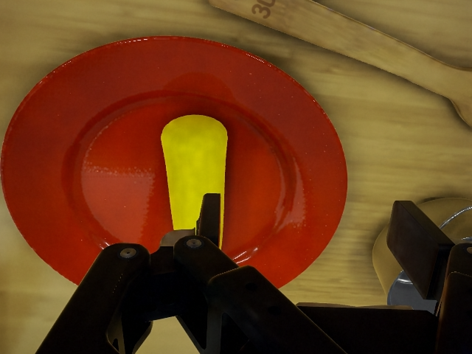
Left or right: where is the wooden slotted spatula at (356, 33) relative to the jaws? right
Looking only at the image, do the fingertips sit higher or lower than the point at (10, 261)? higher
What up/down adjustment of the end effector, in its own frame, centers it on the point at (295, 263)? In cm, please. down 12.5 centimeters
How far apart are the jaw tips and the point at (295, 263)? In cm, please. 19.0 centimeters
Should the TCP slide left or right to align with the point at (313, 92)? right
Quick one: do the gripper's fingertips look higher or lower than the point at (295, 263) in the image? higher
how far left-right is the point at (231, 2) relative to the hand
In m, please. left 0.030 meters
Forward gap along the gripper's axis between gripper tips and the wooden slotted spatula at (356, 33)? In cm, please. 11.0 centimeters
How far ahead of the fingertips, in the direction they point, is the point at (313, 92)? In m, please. 0.128 meters
